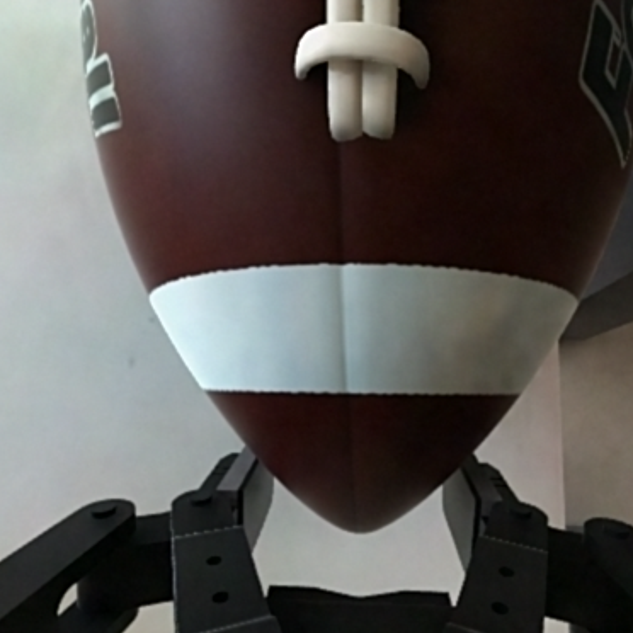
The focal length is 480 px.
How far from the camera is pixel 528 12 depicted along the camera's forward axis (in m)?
0.074

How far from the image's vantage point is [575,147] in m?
0.083

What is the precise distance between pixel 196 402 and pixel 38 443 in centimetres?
8.0

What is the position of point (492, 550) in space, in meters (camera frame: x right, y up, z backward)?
(0.031, -0.041, -0.079)

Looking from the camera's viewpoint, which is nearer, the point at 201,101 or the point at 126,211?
the point at 201,101

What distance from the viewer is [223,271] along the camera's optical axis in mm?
90

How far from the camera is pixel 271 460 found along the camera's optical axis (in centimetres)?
11.2

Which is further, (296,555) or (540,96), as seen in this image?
(296,555)

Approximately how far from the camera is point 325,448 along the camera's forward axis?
10.0cm

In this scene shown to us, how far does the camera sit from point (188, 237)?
92 millimetres

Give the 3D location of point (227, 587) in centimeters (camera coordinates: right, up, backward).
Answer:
(-1.3, -4.1, -7.1)

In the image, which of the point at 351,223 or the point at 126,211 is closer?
the point at 351,223

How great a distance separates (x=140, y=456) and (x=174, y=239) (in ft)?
0.581

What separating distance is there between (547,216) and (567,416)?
0.962m

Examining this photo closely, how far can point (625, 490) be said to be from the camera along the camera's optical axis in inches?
33.84

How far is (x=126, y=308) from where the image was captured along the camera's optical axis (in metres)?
0.257

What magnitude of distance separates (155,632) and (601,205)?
0.248 metres

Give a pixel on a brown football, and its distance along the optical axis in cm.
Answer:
(336, 123), 7.5 cm
